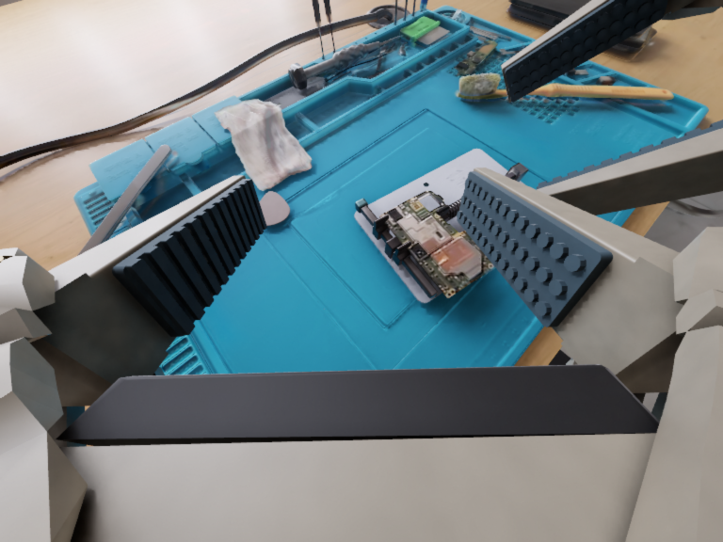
Question: I'd like to know how much farther the black cable at 147,115 is than the white cloth at 265,160 from where the camera is.
Answer: 2.7 centimeters

Question: How far apart, point to point, are the surface at 218,214 and the phone motherboard at 416,224?
Answer: 10.3 centimeters

Question: How far from the camera would you say the tweezers at 138,180 is?
Answer: 15.5 centimeters

Question: For this image, determine the depth of the phone motherboard at 416,224.
Answer: 13.2 centimeters

